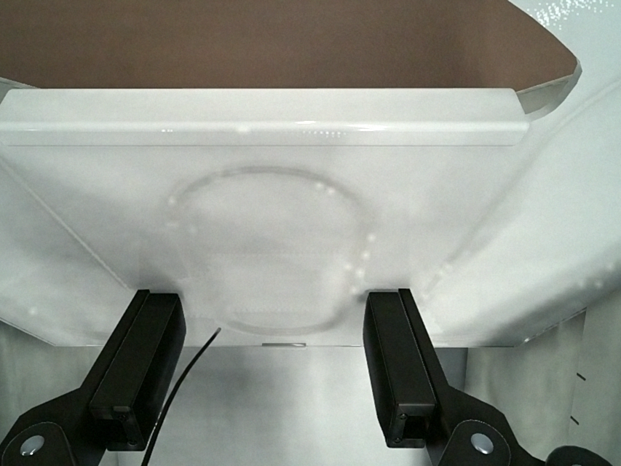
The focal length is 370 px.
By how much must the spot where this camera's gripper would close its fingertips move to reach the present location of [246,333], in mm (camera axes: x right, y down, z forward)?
(-18, 26, 37)

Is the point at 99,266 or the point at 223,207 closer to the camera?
the point at 223,207

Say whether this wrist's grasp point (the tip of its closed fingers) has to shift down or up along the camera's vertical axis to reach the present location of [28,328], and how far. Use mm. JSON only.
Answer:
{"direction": "down", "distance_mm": 22}

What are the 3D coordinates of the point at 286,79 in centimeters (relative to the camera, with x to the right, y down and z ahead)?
(-1.6, -10.1, 24.6)

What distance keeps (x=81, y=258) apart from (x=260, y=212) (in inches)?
2.58

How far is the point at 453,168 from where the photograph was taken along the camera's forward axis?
0.080 m

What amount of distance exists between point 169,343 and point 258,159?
0.072 meters

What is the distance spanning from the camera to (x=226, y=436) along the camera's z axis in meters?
0.276

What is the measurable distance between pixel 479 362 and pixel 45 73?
1.137 ft

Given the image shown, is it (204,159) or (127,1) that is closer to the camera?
(204,159)

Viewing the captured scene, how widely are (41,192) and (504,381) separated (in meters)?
0.250

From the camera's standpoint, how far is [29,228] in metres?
0.102

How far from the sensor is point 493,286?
0.142 metres

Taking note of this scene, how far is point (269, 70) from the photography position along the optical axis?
0.245 m

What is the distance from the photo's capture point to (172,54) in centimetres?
24.1

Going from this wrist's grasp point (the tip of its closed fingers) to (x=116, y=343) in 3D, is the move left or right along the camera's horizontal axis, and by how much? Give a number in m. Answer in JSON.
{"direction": "left", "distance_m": 0.044}

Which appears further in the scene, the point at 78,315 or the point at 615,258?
the point at 78,315

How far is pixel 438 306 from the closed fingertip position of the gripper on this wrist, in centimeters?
6.9

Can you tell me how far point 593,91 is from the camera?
0.065 metres

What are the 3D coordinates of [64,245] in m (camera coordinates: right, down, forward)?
(-0.075, 0.004, 0.110)

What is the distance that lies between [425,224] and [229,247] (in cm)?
5.7

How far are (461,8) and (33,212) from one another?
263 millimetres

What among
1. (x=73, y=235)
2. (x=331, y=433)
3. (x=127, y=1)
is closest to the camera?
(x=73, y=235)

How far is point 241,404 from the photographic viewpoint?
0.272 m

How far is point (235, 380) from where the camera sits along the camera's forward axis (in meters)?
0.268

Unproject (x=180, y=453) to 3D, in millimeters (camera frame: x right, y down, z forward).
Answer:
(-98, 167, 278)

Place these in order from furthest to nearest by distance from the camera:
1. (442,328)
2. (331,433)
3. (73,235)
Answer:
(331,433), (442,328), (73,235)
